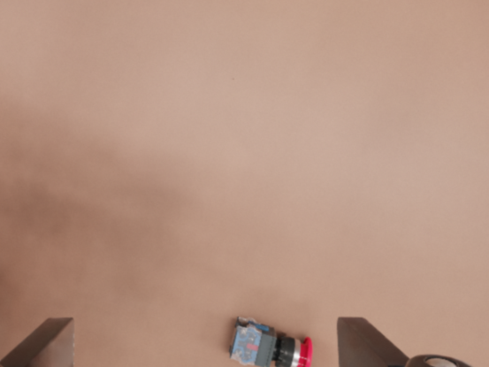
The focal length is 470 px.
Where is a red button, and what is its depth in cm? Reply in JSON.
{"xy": [258, 350], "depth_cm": 46.3}
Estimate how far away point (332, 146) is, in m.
0.505
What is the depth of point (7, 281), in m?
0.498
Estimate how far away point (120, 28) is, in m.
0.514
